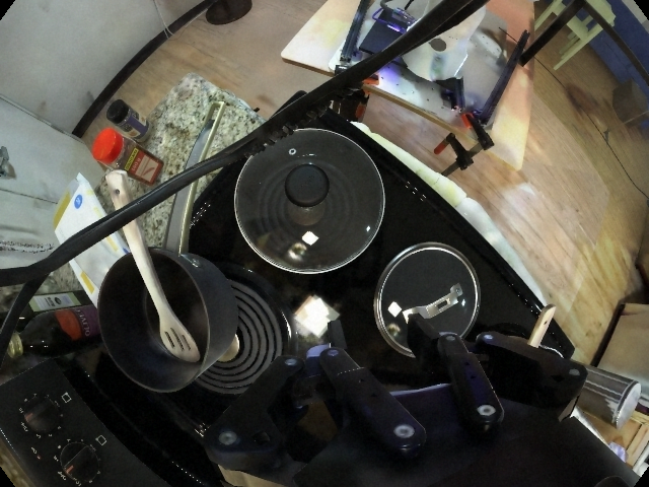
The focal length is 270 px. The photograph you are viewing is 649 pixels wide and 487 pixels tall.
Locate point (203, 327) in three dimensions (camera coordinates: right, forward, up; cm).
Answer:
(-18.0, 36.2, -12.4)

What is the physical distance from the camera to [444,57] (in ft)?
1.464

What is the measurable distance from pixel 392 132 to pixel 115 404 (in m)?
1.525

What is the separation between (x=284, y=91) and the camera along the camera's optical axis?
1.352m

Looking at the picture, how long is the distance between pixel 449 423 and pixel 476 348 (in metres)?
0.058

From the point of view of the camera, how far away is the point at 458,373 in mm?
79

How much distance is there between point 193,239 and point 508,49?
3.443 feet

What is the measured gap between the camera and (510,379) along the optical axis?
0.293 feet

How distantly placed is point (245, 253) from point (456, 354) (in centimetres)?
34.0

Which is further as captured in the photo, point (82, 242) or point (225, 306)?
point (225, 306)

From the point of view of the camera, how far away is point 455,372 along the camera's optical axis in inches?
3.16

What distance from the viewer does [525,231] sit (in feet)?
4.321

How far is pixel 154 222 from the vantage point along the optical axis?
442 millimetres

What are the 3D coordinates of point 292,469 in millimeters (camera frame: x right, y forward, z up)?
(-9, 57, -63)

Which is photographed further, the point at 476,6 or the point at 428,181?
the point at 428,181

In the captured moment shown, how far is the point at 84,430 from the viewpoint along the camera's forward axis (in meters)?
0.185

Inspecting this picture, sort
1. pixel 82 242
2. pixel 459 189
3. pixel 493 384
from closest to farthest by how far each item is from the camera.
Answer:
pixel 82 242 < pixel 493 384 < pixel 459 189

